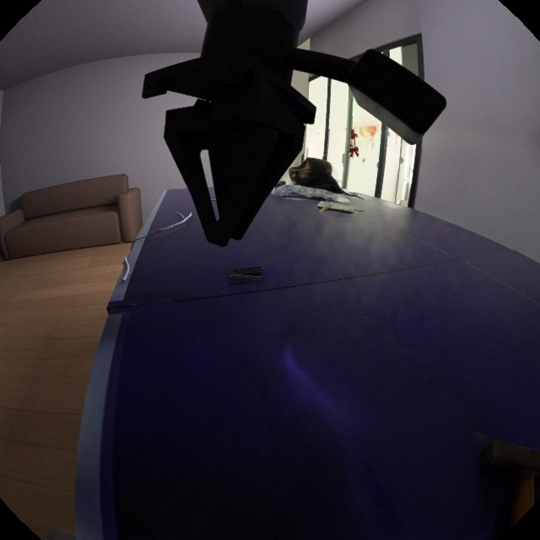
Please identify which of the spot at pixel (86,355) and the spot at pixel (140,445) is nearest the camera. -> The spot at pixel (140,445) is nearer the lens.
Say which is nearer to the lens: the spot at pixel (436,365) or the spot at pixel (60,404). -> That would be the spot at pixel (436,365).
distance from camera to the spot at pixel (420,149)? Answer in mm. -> 1298 millimeters or so.
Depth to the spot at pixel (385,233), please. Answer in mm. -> Around 697 millimeters.
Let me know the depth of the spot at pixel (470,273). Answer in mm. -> The spot at pixel (470,273) sits about 446 millimeters away.
